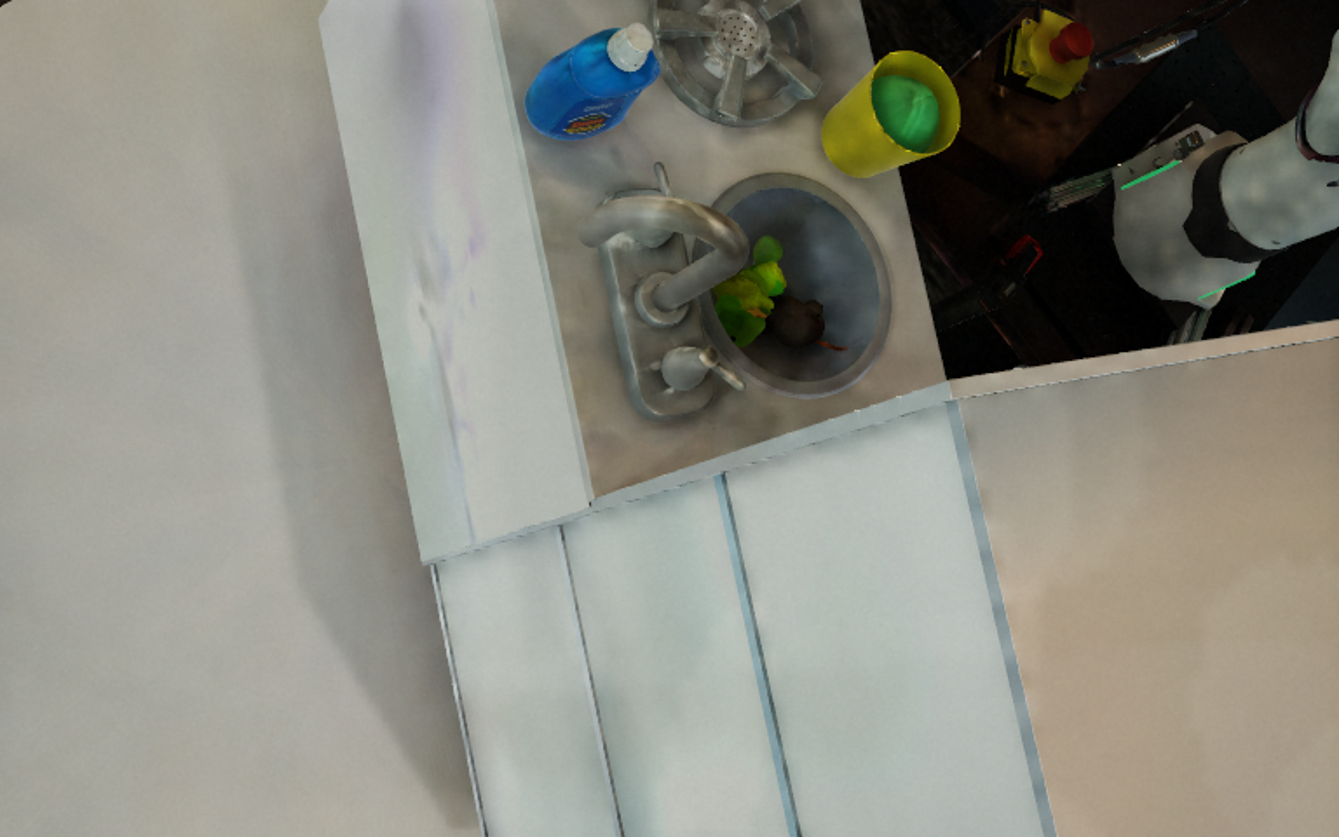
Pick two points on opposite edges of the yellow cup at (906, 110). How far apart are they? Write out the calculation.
Real size: about 10.0 cm
Endpoints: (844, 173), (944, 72)
Apparent size = sqrt((944 - 844)^2 + (173 - 72)^2) = 142 px
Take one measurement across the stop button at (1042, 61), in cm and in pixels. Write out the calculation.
Real size: about 9.2 cm
Endpoints: (1036, 99), (1051, 12)
Apparent size = sqrt((1051 - 1036)^2 + (99 - 12)^2) = 88 px
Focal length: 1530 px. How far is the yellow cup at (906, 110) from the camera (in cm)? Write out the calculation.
Depth = focal length * real size / apparent size = 1530 * 10.0 / 142 = 107.7 cm
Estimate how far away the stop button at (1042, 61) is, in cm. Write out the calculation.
Depth = focal length * real size / apparent size = 1530 * 9.2 / 88 = 160.0 cm
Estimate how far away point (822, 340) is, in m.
1.147
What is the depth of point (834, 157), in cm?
111.5
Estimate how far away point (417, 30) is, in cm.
116.3
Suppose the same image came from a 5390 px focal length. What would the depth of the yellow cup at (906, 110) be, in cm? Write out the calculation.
Depth = focal length * real size / apparent size = 5390 * 10.0 / 142 = 379.6 cm
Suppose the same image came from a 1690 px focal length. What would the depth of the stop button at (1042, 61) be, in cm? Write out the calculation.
Depth = focal length * real size / apparent size = 1690 * 9.2 / 88 = 176.7 cm
